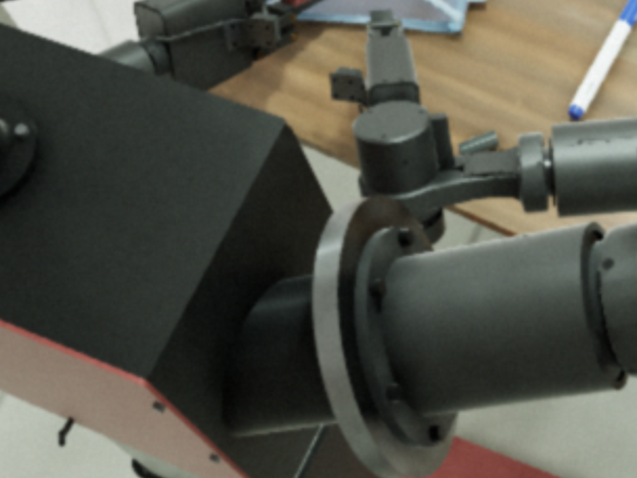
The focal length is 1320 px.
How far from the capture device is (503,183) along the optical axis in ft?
3.266

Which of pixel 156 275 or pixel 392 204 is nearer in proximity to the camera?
pixel 156 275

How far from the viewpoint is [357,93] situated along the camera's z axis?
123.5cm

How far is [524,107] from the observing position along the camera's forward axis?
1.304 m

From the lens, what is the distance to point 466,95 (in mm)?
1325

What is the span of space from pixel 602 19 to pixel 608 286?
0.711 m

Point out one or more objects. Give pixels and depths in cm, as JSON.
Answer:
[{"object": "blue-capped white marker", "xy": [594, 80], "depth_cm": 128.0}]

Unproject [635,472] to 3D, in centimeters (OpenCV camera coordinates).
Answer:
(45.7, 33.6, 186.1)

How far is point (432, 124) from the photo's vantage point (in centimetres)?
98.9

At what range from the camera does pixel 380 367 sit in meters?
0.714

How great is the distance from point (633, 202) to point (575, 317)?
1.057ft

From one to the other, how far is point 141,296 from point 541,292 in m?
0.211

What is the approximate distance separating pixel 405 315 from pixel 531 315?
0.073 m

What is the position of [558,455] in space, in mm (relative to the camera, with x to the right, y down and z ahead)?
(350, 317, 1899)

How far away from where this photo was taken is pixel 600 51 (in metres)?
1.297

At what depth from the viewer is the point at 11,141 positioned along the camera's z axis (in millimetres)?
763
